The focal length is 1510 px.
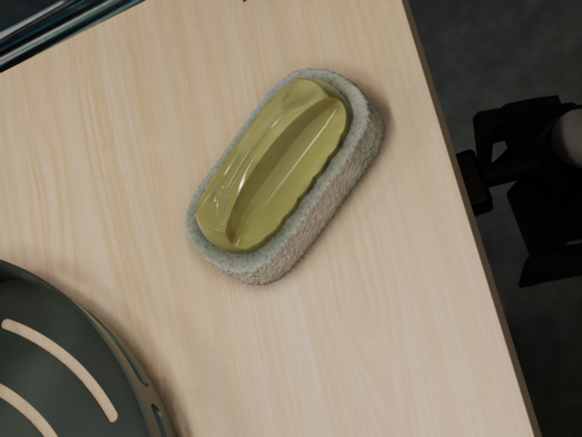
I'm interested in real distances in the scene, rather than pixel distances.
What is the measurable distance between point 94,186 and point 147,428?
175 millimetres

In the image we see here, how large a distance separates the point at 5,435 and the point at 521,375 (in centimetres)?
32.5

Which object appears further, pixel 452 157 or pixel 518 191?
pixel 518 191

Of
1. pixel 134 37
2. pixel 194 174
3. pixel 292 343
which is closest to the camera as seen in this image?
pixel 292 343

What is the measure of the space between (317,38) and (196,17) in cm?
9.6

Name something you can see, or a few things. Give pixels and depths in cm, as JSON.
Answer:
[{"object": "olive green sponge", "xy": [271, 160], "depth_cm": 86.1}]

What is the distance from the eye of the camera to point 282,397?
0.850 meters

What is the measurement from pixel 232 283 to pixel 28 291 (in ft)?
0.486

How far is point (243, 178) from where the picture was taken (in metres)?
0.856

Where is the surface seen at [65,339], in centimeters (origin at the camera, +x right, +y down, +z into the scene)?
(-13.9, 7.5, 93.3)

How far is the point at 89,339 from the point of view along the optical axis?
3.033ft

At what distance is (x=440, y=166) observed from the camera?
2.829ft

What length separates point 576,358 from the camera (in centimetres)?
146.3

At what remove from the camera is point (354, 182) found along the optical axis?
2.888 ft

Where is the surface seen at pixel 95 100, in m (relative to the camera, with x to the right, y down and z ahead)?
(-0.130, -0.078, 1.001)

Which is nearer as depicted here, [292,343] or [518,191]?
[292,343]

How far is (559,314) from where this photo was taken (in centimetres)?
148.8

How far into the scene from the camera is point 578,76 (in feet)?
5.194
